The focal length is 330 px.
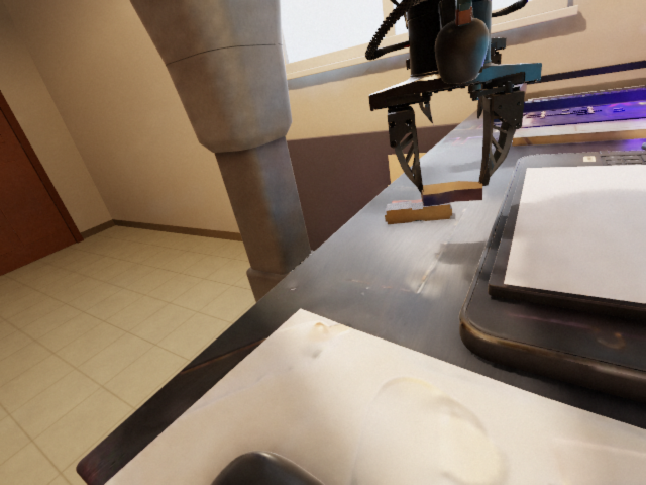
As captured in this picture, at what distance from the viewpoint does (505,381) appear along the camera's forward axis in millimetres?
220

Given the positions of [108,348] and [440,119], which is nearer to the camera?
[440,119]

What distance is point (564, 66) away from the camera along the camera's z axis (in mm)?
1105

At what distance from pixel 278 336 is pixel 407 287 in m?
0.136

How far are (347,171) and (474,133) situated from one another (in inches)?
33.73

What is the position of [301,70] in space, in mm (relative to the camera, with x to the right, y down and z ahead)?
(-103, -814, 1567)

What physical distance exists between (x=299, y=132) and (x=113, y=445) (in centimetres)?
170.5

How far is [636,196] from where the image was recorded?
33.5cm

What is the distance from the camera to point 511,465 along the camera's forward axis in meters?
0.173

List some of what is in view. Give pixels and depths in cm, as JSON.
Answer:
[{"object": "thick wooden block", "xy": [441, 192], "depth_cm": 34.1}, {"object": "black laptop", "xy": [541, 162], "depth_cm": 48.4}, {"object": "long narrow board", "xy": [610, 127], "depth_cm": 63.5}, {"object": "laser cutter", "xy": [561, 102], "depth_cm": 65.9}]

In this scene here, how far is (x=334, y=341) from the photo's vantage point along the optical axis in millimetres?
280

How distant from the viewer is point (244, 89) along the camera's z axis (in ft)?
1.605

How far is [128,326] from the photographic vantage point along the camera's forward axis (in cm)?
173.8

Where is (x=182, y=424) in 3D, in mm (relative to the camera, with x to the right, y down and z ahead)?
(-99, 128, 233)

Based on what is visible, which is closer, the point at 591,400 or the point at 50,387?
the point at 591,400

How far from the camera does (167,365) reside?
141.9cm

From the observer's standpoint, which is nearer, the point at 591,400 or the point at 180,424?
the point at 591,400
